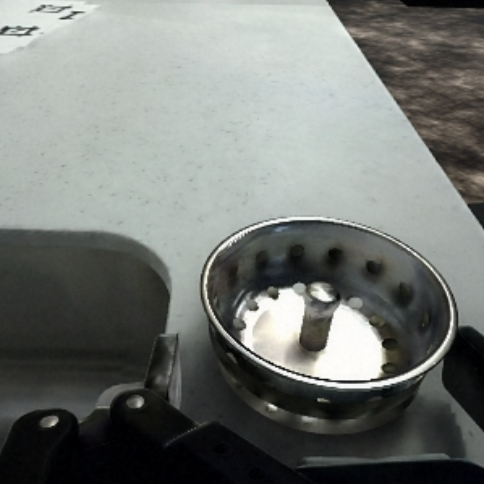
**Question:** Sideways distance, fingertips to the sink drain strainer (metres)? Leave out the unit. Count right as positive.
**Answer:** -0.007

**Question:** What's the hand-relative offset to the point at <473, 248> (metres)? Leave out the unit. Positive means right and down and forward.
**Answer:** [0.091, -0.015, 0.065]

**Question:** remaining gripper advance to the sink drain strainer (metres)? Leave out the unit.
**Answer:** 0.012

